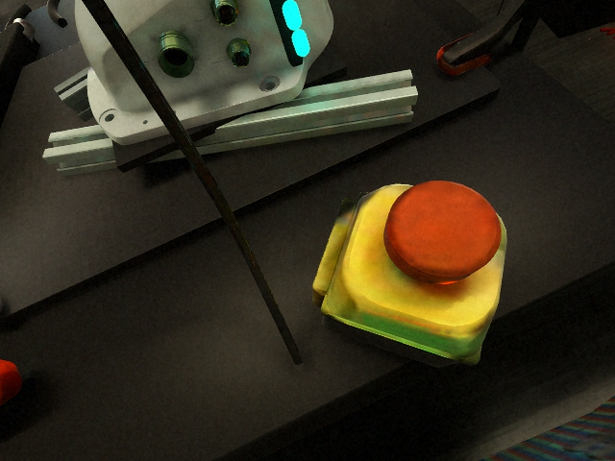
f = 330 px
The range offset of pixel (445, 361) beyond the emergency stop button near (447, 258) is 1.8 inches.
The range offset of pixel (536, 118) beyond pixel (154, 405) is 2.2 inches.
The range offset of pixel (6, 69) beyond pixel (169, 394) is 5.4 inches.
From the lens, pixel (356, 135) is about 10.4 inches away.
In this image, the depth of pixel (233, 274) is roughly 9.5 inches.
